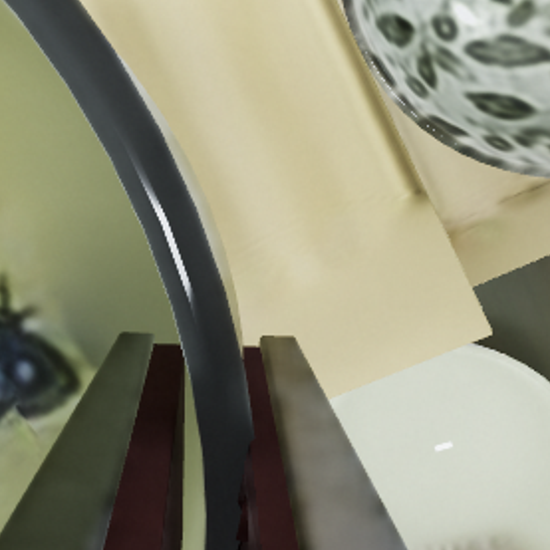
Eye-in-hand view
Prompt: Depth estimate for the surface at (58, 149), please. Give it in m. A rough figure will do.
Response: 0.09 m

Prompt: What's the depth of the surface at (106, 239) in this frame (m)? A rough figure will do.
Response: 0.09 m

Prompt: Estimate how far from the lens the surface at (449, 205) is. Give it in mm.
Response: 252 mm

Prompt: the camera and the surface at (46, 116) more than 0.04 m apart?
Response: yes

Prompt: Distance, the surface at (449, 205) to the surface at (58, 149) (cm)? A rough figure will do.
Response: 18 cm

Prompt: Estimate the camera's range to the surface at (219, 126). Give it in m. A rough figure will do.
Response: 0.20 m

